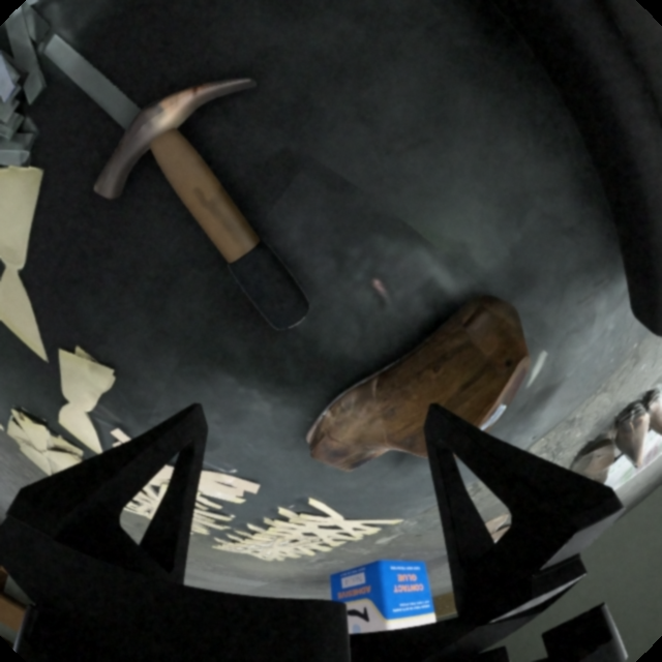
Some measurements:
Prompt: What's the z-distance of the spot at pixel (121, 205) from the camera?
Response: About 18.1 cm from the camera.

Prompt: The spot at pixel (543, 96) vs the loose grey strip at (92, 77), which is nearer the lens?
Response: That would be the loose grey strip at (92, 77).

Prompt: Let me know the depth of the spot at pixel (602, 266).
Response: Roughly 22.9 cm from the viewpoint.

Prompt: Is the spot at pixel (392, 619) less than 40 cm away from where the picture was taken? (yes/no)
Response: No.

Prompt: Measure how far the hammer at (160, 134) and the loose grey strip at (92, 77) are from each other.
Response: The distance is about 9.2 cm.

